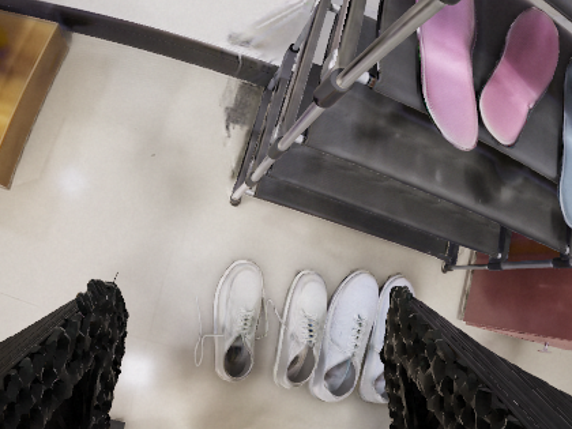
Estimate the distance from the camera to the black shoe rack at column 373, row 168. (in metres) Just the number. Answer: 0.537
Does the pink insole at column 441, row 85 appear closer to the camera than pixel column 48, row 198 in this picture? Answer: yep
Tell me the distance from the viewpoint to pixel column 66, row 420. (in metres) Just the number. Answer: 0.074
For this image, is the camera closer to pixel column 146, row 36 or not, when compared with pixel column 482, row 349? Answer: nope
